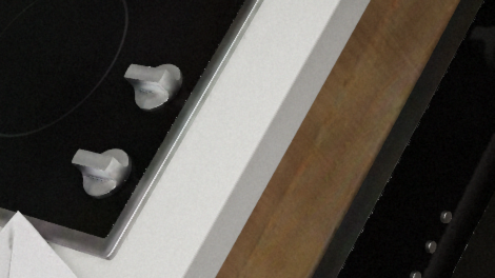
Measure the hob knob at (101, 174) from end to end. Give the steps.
Actual span ≈ 3.3 cm
Opposite edges: (101, 153), (102, 198)
Span in pixels = sqrt((102 - 101)^2 + (198 - 153)^2) = 45 px
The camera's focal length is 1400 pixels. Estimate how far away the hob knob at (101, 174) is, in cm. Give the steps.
Depth = focal length * actual span / span in pixels = 1400 * 3.3 / 45 = 102.7 cm
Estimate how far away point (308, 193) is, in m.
1.036
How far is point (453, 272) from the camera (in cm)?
114.2
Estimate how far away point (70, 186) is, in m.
1.041
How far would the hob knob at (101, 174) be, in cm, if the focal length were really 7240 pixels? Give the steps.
Depth = focal length * actual span / span in pixels = 7240 * 3.3 / 45 = 530.9 cm
